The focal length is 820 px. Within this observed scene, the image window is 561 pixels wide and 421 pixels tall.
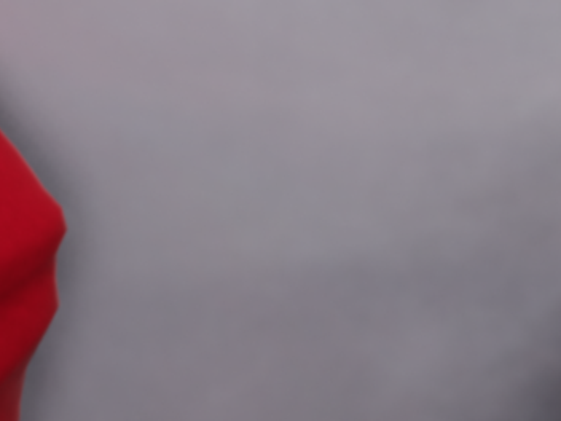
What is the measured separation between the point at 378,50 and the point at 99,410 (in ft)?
0.268

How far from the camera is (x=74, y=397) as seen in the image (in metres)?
0.148

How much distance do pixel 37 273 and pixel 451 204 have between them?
79mm

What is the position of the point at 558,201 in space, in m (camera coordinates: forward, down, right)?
(0.161, -0.002, 0.055)

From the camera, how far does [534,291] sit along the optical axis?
16.4cm

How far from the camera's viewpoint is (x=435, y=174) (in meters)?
0.154

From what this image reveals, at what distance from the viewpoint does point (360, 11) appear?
0.472 feet

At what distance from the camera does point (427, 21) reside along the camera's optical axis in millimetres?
147

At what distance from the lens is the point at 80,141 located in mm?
138

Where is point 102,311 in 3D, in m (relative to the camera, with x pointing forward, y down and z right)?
(0.146, 0.018, -0.031)

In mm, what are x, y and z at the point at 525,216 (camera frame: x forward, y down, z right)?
(160, 1, 48)

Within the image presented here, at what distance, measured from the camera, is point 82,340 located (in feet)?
0.479

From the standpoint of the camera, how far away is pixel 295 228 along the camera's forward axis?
0.150m

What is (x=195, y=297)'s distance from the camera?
149 millimetres
